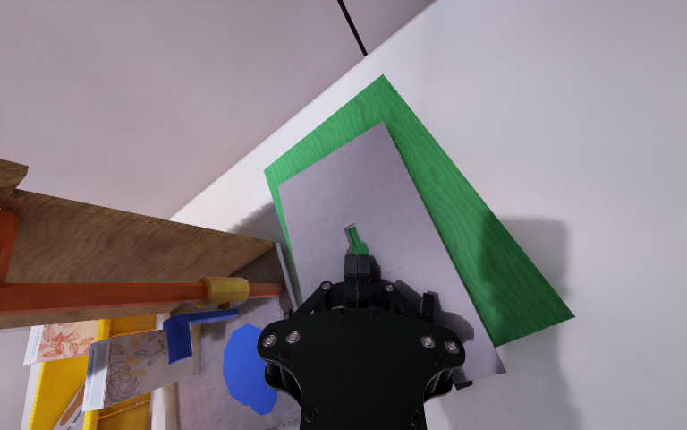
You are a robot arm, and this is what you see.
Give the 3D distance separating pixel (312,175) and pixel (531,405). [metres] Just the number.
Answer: 0.238
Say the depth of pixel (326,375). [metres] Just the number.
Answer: 0.095
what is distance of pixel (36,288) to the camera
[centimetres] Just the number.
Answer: 12.5
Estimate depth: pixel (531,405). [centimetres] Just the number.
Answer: 17.5
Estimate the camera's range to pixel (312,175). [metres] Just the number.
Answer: 0.212
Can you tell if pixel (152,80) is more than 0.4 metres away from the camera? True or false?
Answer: false
